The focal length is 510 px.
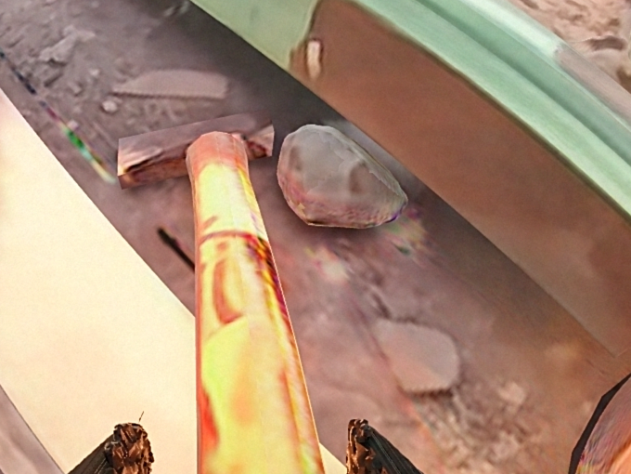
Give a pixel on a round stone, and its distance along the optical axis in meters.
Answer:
(326, 197), 0.219 meters

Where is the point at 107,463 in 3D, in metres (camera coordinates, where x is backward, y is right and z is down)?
(-0.072, -0.032, 0.038)

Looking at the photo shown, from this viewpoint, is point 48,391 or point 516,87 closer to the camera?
point 48,391

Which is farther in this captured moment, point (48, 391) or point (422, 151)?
point (422, 151)

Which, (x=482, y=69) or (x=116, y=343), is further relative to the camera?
(x=482, y=69)

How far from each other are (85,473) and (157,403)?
63 millimetres

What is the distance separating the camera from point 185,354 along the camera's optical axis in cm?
14.2

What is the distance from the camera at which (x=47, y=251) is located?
0.471 feet

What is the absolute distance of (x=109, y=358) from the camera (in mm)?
132

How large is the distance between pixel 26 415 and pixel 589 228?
188 mm

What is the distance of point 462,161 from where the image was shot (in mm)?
187

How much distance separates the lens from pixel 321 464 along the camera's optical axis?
0.103 m

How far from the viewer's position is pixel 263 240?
0.168 meters

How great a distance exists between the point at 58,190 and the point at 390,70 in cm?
13.1

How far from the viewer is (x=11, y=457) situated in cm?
14.5

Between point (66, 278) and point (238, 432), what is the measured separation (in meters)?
0.076

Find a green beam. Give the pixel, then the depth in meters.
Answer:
(558,204), 0.171 meters

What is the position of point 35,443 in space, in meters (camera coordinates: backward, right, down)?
(-0.149, -0.095, 0.075)

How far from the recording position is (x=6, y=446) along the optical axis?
14.6 centimetres
